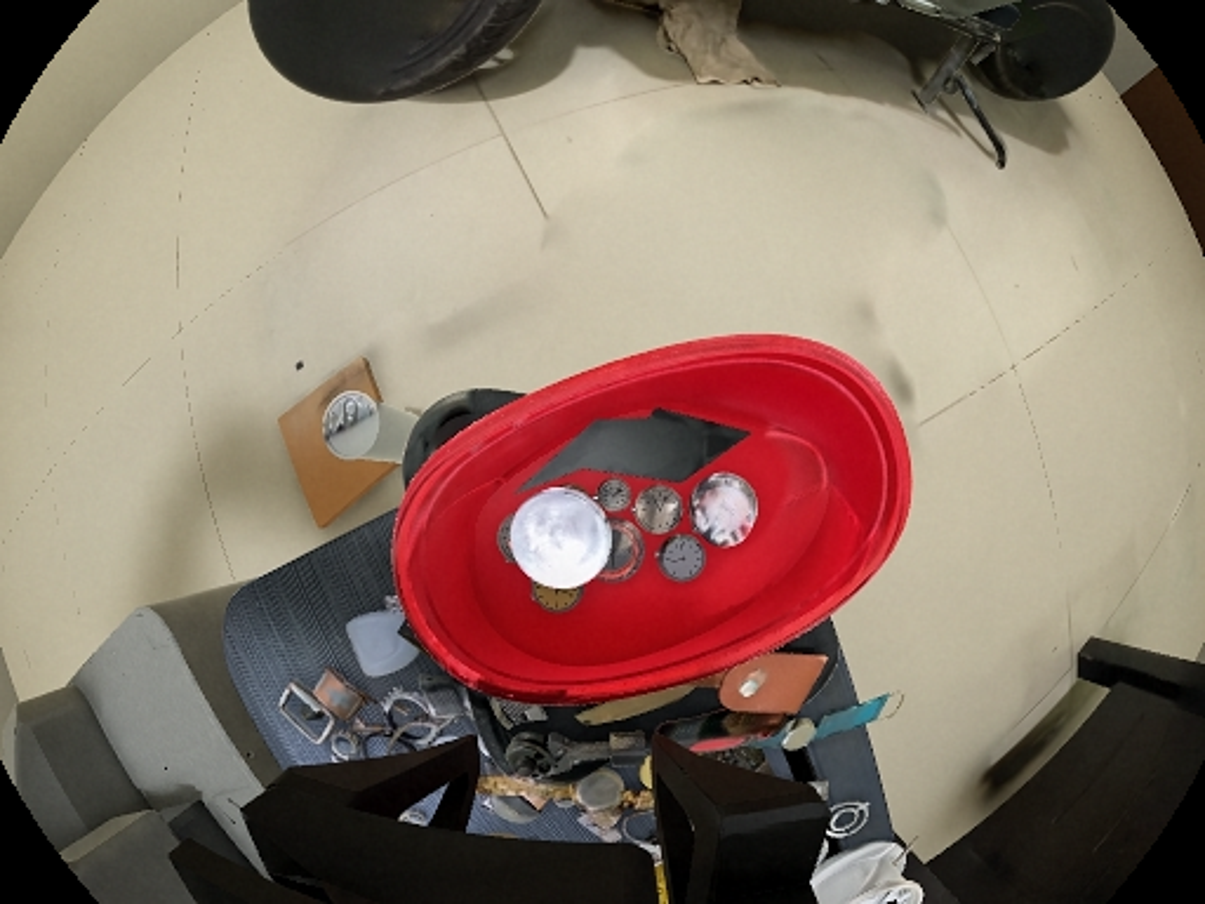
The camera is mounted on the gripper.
The physical width of the large silver disc at x=577, y=542 comes out to 45 mm.
Looking at the flat black angular sheet at x=676, y=439 and the can at x=358, y=424, what sits nearer the lens is the flat black angular sheet.
